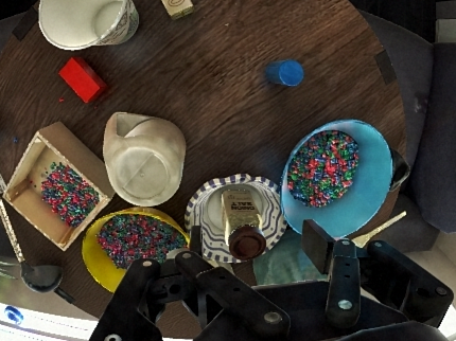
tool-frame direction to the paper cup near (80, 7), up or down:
Up
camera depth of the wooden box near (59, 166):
33.8cm
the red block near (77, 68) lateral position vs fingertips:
Left: 18.3cm
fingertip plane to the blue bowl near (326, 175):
17.2cm
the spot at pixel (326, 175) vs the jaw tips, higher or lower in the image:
Higher
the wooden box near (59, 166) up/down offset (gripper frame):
Up: 1.9cm
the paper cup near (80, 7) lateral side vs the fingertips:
Left
